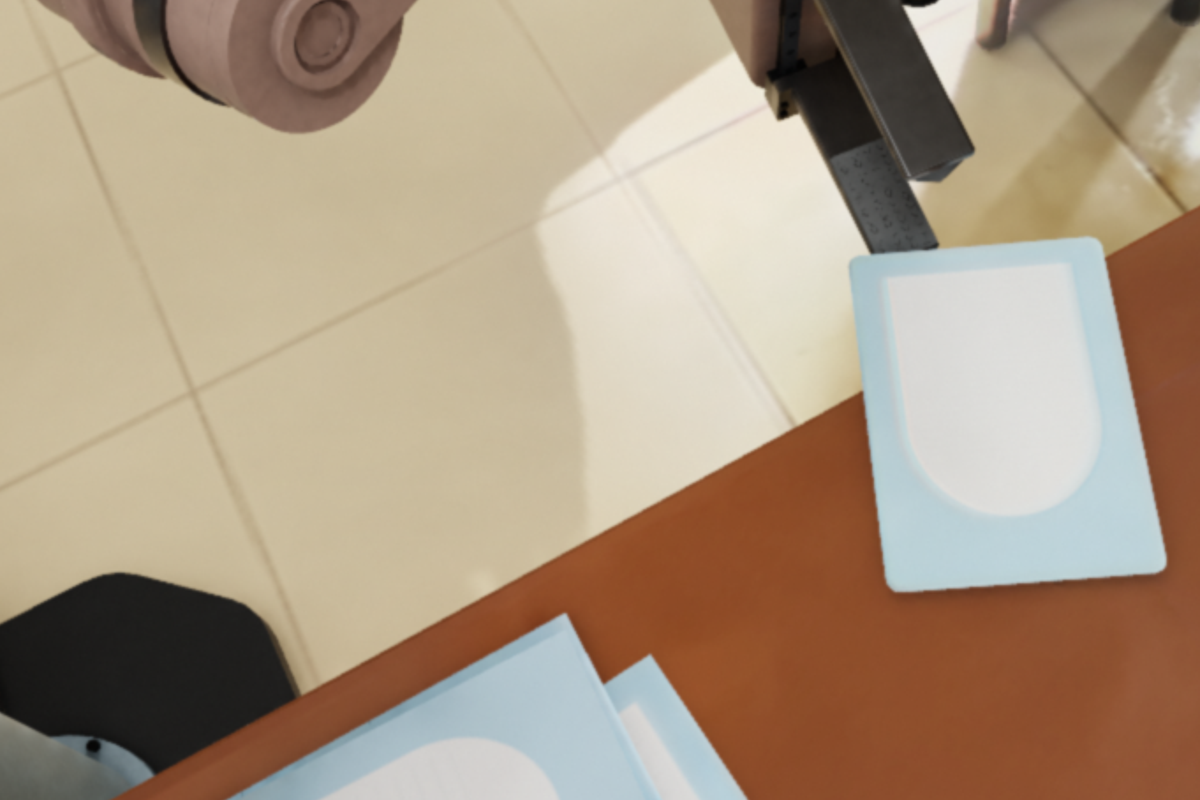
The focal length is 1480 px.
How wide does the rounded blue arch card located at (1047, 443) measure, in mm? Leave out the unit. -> 97
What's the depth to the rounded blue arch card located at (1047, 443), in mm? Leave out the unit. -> 531
